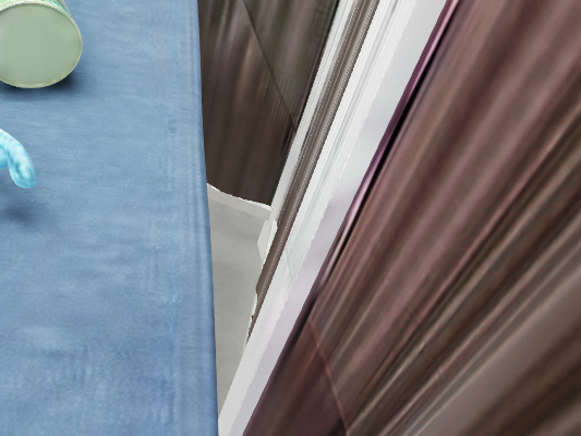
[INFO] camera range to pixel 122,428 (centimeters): 26.4
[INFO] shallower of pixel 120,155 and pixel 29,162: pixel 29,162
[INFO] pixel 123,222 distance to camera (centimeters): 35.0
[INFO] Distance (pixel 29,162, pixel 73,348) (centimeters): 10.4
